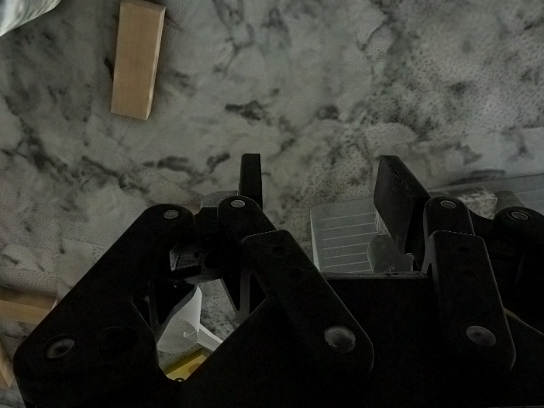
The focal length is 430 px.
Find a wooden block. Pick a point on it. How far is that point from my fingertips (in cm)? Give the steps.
Where the fingertips would meet: pixel (316, 172), depth ≈ 17.3 cm
Wooden block: pixel (130, 74), depth ≈ 28.6 cm
Ahead = object depth - fingertip depth = 28.6 - 17.3 = 11.3 cm
Right of the fingertips ≈ -11.0 cm
Down from the fingertips ≈ -6.7 cm
Straight-line distance = √(ahead² + right² + down²) = √(11.3² + (-11.0)² + (-6.7)²) = 17.1 cm
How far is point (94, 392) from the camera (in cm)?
7.4
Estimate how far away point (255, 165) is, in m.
0.153
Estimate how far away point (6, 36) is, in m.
0.285
